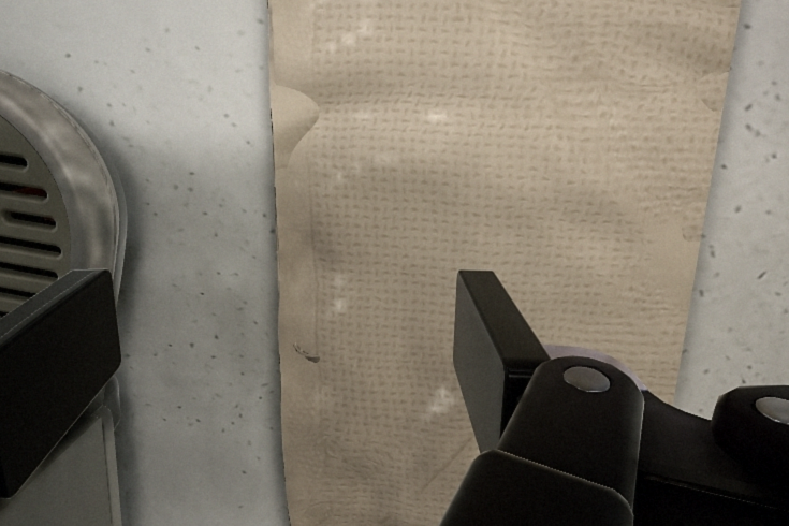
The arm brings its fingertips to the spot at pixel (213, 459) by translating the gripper 6.3 cm left, 14.7 cm down and 13.0 cm forward.
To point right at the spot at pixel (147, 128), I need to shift 8.0 cm left and 2.4 cm up.
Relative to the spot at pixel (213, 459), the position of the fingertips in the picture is higher.
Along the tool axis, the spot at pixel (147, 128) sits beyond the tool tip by 13.3 cm.
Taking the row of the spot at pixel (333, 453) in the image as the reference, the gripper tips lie above it.
